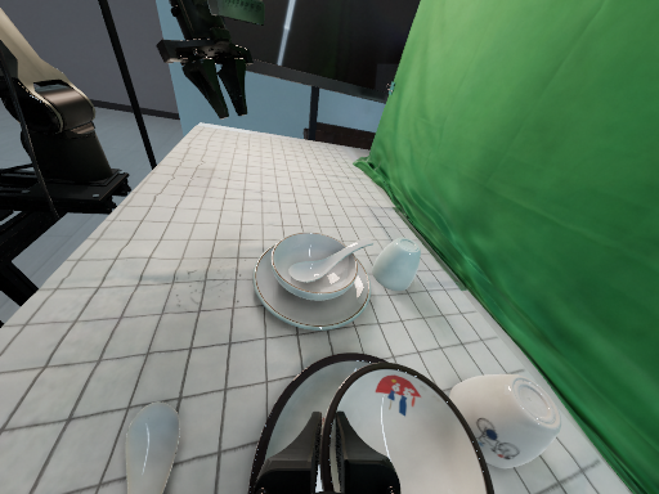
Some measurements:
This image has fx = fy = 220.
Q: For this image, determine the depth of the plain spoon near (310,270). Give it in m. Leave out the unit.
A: 0.336
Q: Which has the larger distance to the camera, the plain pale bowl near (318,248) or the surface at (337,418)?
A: plain pale bowl near (318,248)
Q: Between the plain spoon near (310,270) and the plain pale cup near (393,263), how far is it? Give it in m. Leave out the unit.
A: 0.132
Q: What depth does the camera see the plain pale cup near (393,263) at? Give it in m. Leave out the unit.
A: 0.344
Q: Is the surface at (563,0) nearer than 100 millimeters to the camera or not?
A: no
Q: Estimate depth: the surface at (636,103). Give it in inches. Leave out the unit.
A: 9.4
